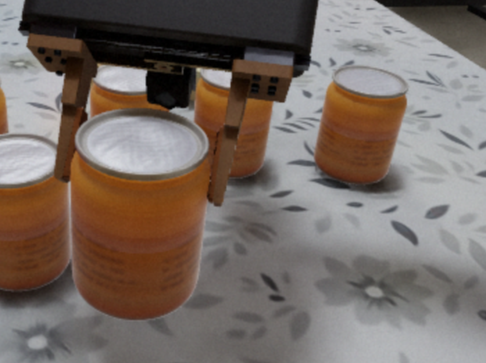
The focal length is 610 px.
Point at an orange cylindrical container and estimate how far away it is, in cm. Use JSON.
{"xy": [15, 194], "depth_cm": 36.2}
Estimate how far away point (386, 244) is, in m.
0.464
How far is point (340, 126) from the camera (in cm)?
50.6
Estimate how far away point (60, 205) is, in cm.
38.4
